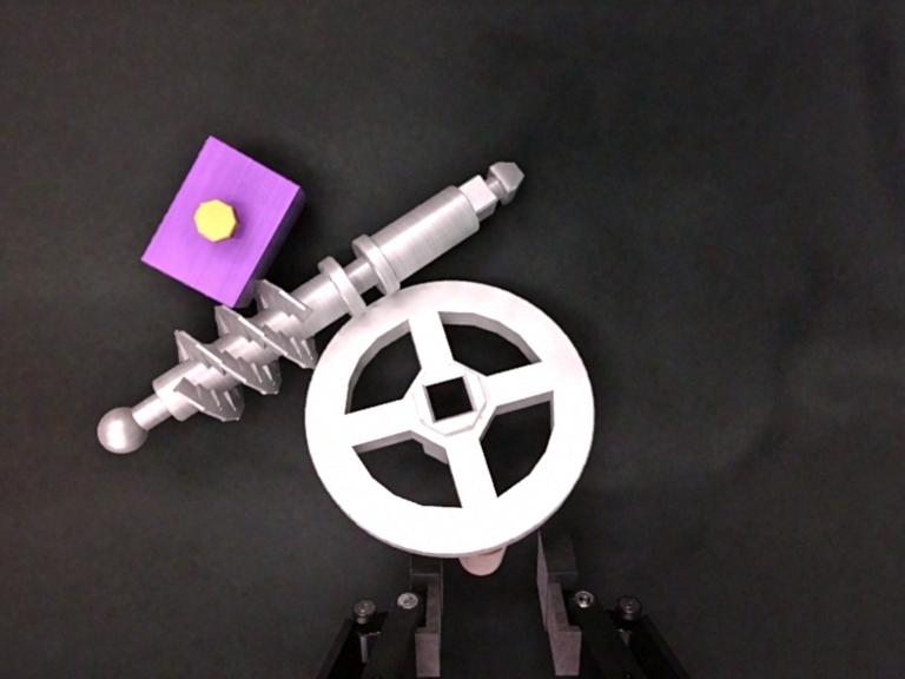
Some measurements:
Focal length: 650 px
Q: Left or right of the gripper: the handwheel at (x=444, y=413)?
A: left
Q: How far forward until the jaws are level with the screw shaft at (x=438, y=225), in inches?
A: approximately 1.0 inches
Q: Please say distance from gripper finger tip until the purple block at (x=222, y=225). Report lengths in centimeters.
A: approximately 11.0 centimeters
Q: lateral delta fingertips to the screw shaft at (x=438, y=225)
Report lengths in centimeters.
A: left: 1.4 centimeters
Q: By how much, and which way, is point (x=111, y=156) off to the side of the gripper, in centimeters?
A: left: 10.0 centimeters
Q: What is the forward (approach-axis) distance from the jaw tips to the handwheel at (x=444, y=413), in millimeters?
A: approximately 16 millimeters
